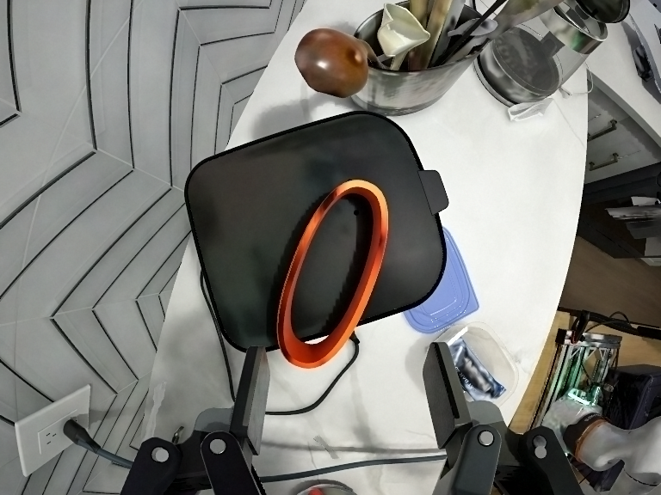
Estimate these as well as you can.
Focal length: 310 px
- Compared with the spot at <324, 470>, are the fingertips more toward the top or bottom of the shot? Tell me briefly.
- The fingertips are closer to the top edge than the spot at <324, 470>.
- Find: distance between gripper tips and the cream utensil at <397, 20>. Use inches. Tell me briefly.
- 14.0 inches in a straight line.
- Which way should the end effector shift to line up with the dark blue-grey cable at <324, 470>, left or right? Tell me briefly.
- left
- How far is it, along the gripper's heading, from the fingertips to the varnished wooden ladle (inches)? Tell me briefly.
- 7.4 inches.
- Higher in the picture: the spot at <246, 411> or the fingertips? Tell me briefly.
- The fingertips are higher in the picture.
